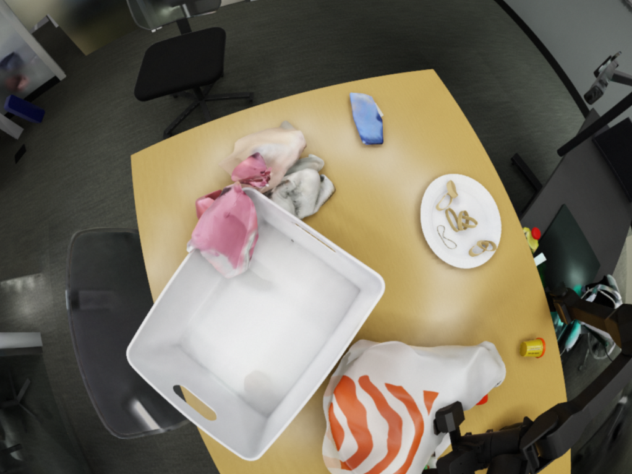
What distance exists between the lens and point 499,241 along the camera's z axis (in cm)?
61.9

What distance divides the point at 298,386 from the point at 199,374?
20.2cm

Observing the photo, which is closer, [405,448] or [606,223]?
[405,448]

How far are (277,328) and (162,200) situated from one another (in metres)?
0.406

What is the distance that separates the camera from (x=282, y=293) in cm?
58.4

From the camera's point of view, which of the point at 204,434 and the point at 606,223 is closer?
the point at 204,434

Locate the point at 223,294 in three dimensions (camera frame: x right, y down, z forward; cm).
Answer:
(-19.4, 12.0, 58.1)

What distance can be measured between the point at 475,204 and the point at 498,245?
0.118 meters

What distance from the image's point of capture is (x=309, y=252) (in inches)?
23.63

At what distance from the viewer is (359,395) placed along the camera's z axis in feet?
1.423

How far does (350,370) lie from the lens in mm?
459

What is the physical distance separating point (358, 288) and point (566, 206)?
0.802 m

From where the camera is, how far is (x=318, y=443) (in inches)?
20.14

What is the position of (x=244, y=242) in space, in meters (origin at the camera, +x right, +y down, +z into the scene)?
(-0.127, 0.009, 0.506)

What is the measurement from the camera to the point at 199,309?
56.4 centimetres

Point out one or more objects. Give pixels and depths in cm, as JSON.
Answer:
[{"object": "pink cloth", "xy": [230, 217], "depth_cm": 44.8}, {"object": "chair", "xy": [189, 56], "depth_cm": 116.1}, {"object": "blue cloth", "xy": [372, 132], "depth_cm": 65.1}, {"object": "white plastic bin", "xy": [203, 330], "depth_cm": 56.2}]

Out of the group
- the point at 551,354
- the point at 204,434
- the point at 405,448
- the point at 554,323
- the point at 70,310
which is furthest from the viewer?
the point at 554,323

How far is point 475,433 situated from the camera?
1.678 ft
